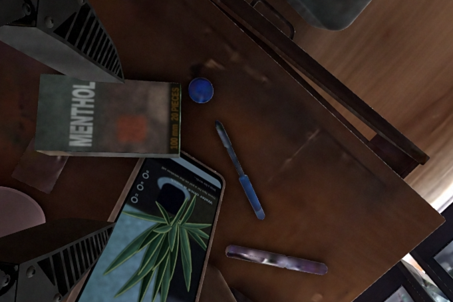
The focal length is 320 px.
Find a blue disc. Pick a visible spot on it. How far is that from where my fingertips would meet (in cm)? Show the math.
Where the fingertips would meet: at (106, 151), depth ≈ 17.8 cm
Blue disc: at (196, 86), depth ≈ 25.9 cm
Ahead = object depth - fingertip depth = 25.9 - 17.8 = 8.1 cm
Right of the fingertips ≈ 3.4 cm
Down from the fingertips ≈ -5.4 cm
Straight-line distance = √(ahead² + right² + down²) = √(8.1² + 3.4² + (-5.4)²) = 10.3 cm
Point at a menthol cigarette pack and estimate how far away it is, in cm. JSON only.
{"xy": [137, 113], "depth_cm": 23.5}
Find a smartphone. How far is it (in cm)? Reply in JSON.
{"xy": [159, 239], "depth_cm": 23.0}
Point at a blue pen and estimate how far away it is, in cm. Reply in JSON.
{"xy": [260, 213], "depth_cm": 32.5}
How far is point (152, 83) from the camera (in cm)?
24.0
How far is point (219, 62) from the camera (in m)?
0.262
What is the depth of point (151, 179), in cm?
24.9
